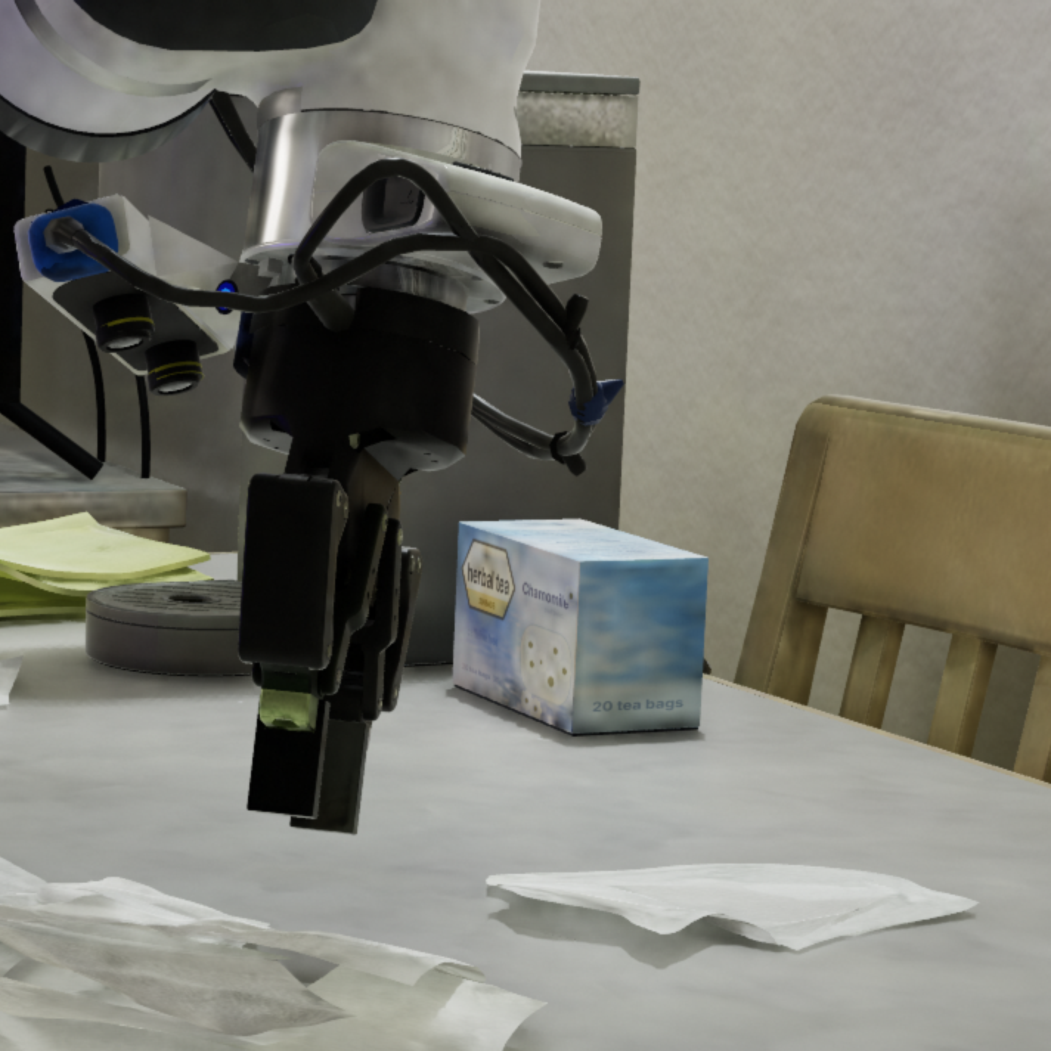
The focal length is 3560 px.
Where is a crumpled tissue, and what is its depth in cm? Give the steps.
Location: (791, 914)
Endpoints: (488, 885), (934, 917)
Size in the image = sqrt((934 - 488)**2 + (917 - 885)**2) = 447 px
Real size ~ 16.2 cm
Depth = focal length * real size / size in the image = 3560 * 16.2 / 447 = 129.0 cm
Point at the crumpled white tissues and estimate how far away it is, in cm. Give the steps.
Location: (118, 910)
Endpoints: (64, 901), (485, 979)
Size in the image = sqrt((485 - 64)**2 + (979 - 901)**2) = 428 px
Real size ~ 13.8 cm
Depth = focal length * real size / size in the image = 3560 * 13.8 / 428 = 114.8 cm
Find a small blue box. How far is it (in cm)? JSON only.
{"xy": [579, 660], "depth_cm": 159.3}
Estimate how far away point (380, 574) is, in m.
1.175
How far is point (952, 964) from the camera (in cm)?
122.7
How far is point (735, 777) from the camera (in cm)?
152.6
